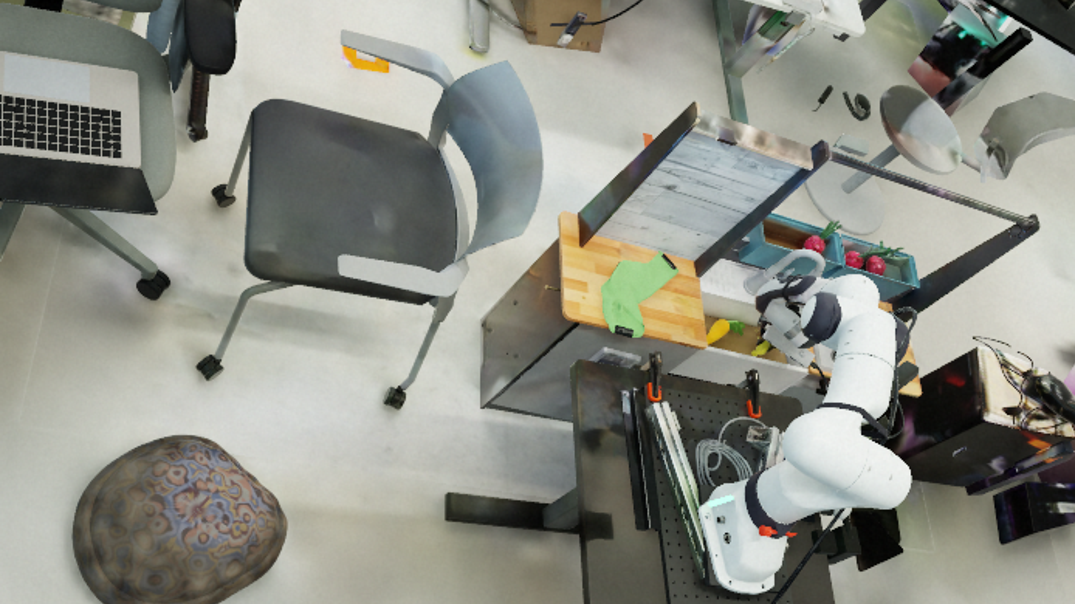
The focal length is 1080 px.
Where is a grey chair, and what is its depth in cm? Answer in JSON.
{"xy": [315, 211], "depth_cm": 235.9}
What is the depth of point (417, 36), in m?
3.42
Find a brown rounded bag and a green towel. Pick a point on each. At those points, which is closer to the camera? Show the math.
Brown rounded bag: pixel (183, 507), depth ≈ 228.6 cm
Green towel: pixel (628, 287), depth ≈ 258.2 cm
Comparison: 228.6 < 258.2
Closer: brown rounded bag
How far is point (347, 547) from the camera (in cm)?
255.1
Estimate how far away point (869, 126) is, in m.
4.48
